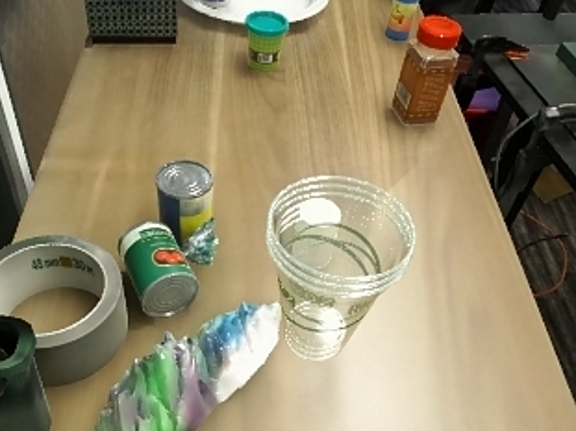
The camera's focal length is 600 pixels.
Relative to the camera, the patterned box at pixel x=108, y=19 sits at a depth of 732 mm.
The range from the camera to the crumpled plastic wrapper at pixel x=176, y=394 is 381 mm.
The estimated depth of the clear plastic cup at pixel x=339, y=237 from the camera is 437 mm.
The camera sees point x=315, y=143 at a depth of 652 mm.
The red lidded spice bottle at pixel x=428, y=95 appears at a camera distance of 669 mm.
The distance between the lens and point x=402, y=394 is 435 mm.
